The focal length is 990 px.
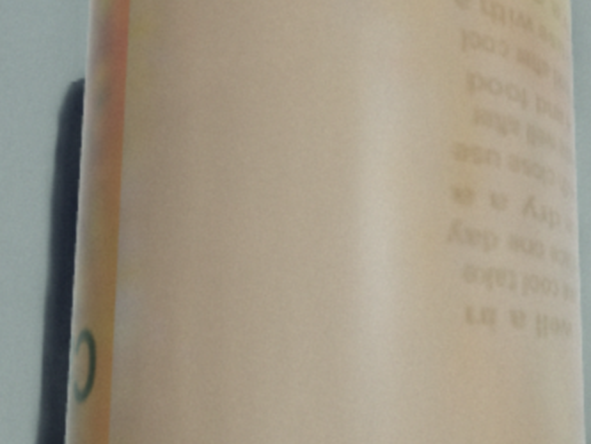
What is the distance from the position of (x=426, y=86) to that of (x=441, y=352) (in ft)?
0.07

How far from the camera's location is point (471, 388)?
7.8 centimetres

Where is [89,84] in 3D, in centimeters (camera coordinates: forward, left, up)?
(9.7, 2.0, 1.3)

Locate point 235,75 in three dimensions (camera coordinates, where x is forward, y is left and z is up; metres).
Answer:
(0.083, 0.005, 0.012)

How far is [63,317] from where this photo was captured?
0.13 m

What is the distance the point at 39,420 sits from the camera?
0.420 ft

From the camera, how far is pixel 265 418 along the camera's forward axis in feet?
0.25

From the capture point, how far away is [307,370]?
0.08m

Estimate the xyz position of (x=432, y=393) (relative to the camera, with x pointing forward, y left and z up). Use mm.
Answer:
(77, -11, -13)

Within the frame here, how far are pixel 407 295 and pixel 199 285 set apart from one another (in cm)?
1.7

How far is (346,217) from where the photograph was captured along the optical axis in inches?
3.10

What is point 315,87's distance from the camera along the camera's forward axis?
0.08 m

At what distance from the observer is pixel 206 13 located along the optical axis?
85mm

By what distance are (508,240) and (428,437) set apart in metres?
0.02

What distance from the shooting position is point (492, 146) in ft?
0.27

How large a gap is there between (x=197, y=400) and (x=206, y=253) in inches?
0.46

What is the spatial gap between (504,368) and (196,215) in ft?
0.09
